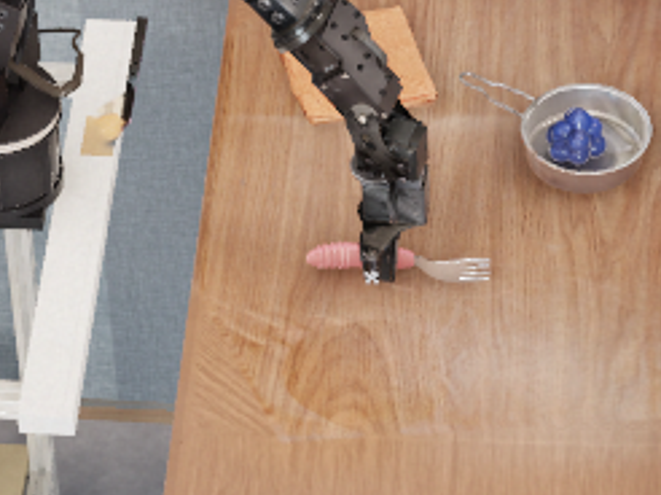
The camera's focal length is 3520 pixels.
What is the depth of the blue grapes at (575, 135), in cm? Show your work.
True size ≈ 4.2 cm
Edge pixels: (548, 144), (601, 128)
Size in the image = √((601 - 548)² + (144 - 128)²) = 55 px
Distance from the camera = focal length · true size / size in the image = 3520 · 4.2 / 55 = 268.8 cm
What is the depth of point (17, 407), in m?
2.564
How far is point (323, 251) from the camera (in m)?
2.608
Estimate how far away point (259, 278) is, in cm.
261.9
